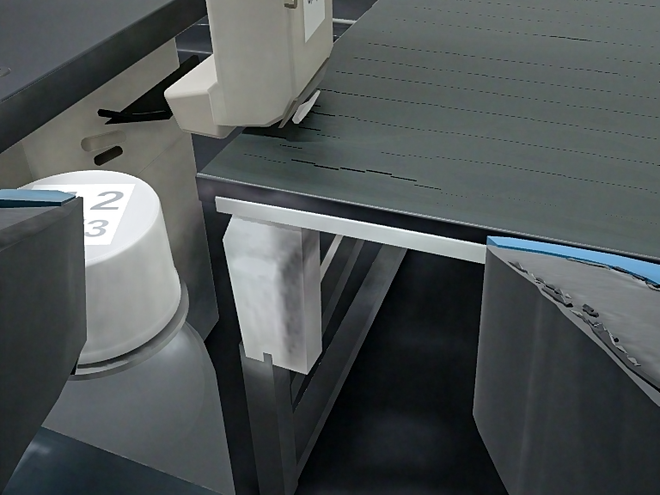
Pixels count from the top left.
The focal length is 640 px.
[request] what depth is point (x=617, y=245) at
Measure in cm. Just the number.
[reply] 14.5
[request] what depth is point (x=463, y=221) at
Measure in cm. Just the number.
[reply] 15.3
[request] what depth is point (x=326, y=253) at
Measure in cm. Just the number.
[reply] 29.0
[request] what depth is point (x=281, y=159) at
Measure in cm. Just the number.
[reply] 17.7
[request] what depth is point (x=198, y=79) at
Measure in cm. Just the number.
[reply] 19.2
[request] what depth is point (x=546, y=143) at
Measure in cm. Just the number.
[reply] 18.4
